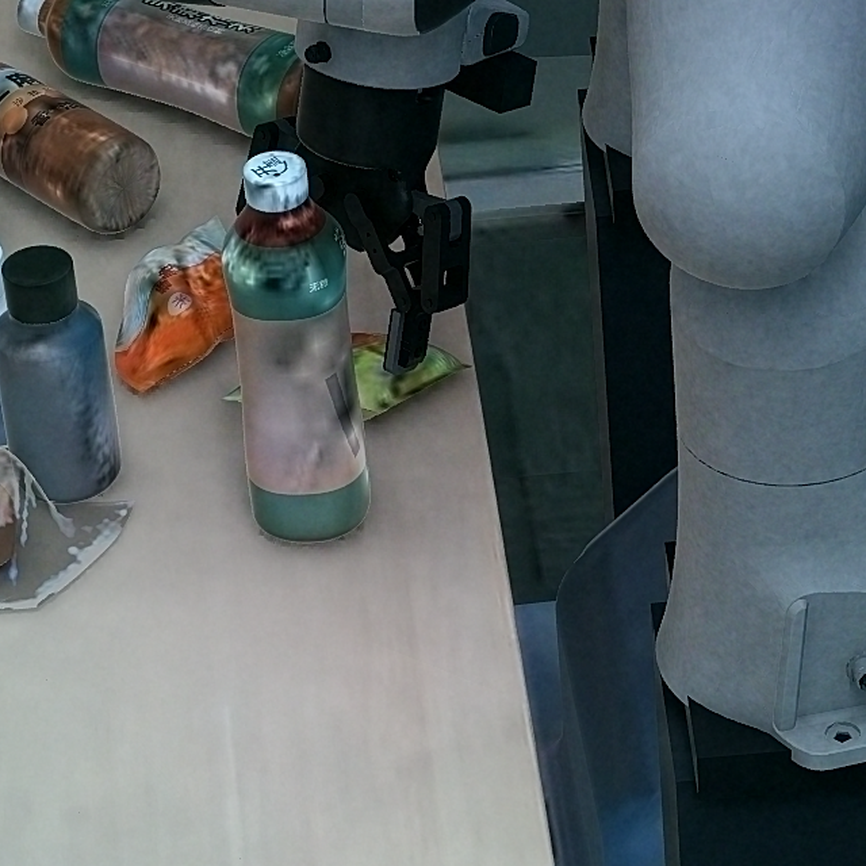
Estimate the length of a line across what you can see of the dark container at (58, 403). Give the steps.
True size ≈ 5.9 cm
Edge pixels: (2, 412), (113, 395)
Size in the image = √((113 − 2)² + (412 − 395)²) = 112 px
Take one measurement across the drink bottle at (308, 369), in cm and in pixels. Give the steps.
True size ≈ 5.9 cm
Edge pixels: (239, 377), (354, 365)
Size in the image = √((354 − 239)² + (377 − 365)²) = 116 px
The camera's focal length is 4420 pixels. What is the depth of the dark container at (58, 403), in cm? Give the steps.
Depth = focal length × true size / size in the image = 4420 × 5.9 / 112 = 232.8 cm
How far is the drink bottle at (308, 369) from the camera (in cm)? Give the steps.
Depth = focal length × true size / size in the image = 4420 × 5.9 / 116 = 224.8 cm
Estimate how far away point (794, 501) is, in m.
2.06
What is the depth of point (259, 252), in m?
2.21
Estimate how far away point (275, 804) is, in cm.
214.5
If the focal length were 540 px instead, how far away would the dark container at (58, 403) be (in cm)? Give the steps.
Depth = focal length × true size / size in the image = 540 × 5.9 / 112 = 28.4 cm
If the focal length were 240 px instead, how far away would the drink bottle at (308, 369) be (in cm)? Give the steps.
Depth = focal length × true size / size in the image = 240 × 5.9 / 116 = 12.2 cm
